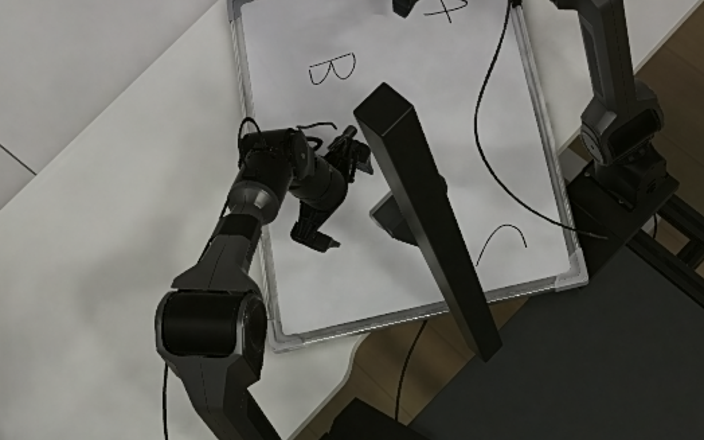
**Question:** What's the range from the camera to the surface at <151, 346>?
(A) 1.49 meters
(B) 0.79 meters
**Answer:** A

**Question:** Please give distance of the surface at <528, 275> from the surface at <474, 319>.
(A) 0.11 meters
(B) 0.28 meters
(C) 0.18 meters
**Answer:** C

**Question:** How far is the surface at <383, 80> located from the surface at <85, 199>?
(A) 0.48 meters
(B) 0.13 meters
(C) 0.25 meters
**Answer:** A

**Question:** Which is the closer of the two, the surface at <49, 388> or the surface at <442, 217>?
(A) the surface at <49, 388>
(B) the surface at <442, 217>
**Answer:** B

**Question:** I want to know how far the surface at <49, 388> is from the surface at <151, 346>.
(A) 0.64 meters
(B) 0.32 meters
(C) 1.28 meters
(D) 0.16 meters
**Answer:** D

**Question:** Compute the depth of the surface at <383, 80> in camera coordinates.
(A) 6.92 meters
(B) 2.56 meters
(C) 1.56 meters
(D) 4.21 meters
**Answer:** C

